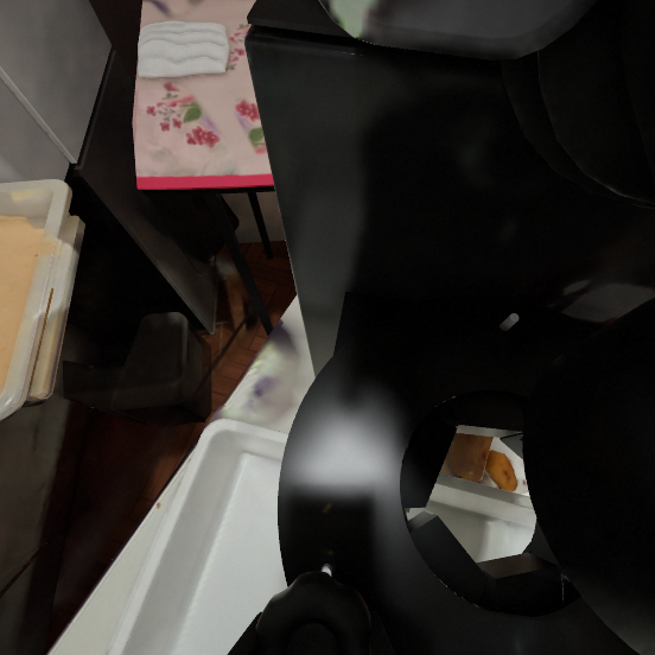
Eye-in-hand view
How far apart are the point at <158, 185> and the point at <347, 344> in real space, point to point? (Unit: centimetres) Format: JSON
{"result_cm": 52.6}
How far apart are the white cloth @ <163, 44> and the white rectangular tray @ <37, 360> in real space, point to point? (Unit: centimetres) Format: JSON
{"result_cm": 58.3}
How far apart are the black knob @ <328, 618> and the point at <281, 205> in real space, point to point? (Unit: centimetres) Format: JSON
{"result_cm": 17.2}
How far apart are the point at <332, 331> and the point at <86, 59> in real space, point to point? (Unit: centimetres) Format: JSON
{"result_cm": 90.3}
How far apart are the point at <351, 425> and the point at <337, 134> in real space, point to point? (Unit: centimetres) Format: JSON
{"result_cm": 12.4}
